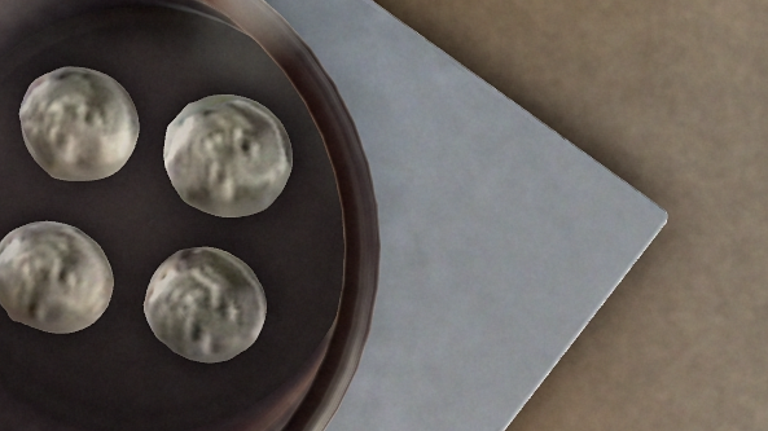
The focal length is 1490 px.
Operator: Would you say the small silver disc located at (202, 144) is wider than 5.1 centimeters? True or false?
Robot: false
